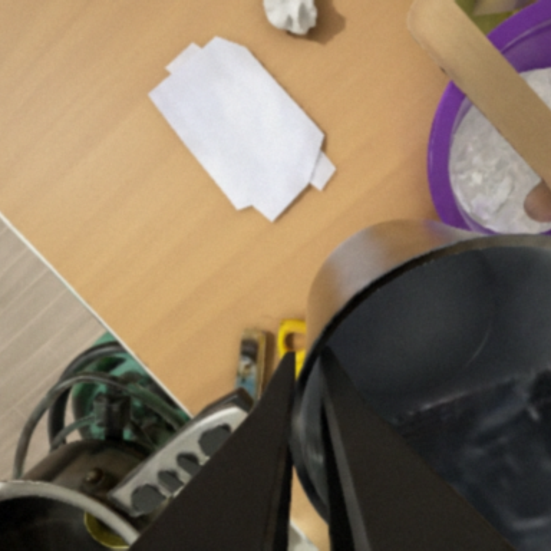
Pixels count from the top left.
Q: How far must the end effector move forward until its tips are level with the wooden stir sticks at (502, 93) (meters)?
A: It's 0.127 meters.
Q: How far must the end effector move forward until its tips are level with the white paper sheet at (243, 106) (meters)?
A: It's 0.195 meters.
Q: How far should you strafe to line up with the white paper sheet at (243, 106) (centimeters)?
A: That's 4.5 centimeters left.
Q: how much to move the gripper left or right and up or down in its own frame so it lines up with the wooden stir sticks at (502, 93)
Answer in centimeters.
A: It's 10.6 centimeters right and 7.2 centimeters up in the gripper's frame.
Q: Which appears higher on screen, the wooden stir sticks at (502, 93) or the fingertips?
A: The wooden stir sticks at (502, 93) is higher in the frame.
